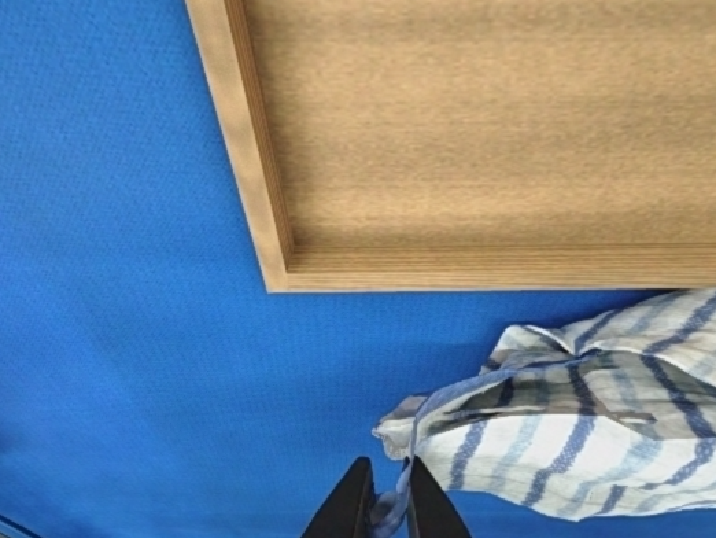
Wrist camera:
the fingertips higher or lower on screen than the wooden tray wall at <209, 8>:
lower
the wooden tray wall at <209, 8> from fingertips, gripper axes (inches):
left: 1 / up: 4 / forward: 1
